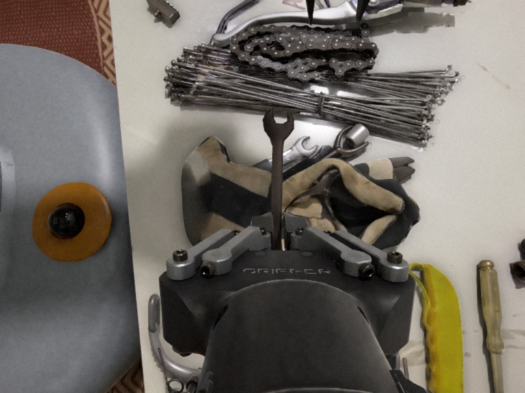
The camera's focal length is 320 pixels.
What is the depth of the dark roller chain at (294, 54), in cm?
34.6
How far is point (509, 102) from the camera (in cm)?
35.4
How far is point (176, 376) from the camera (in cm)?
31.6
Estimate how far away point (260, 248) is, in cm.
15.6
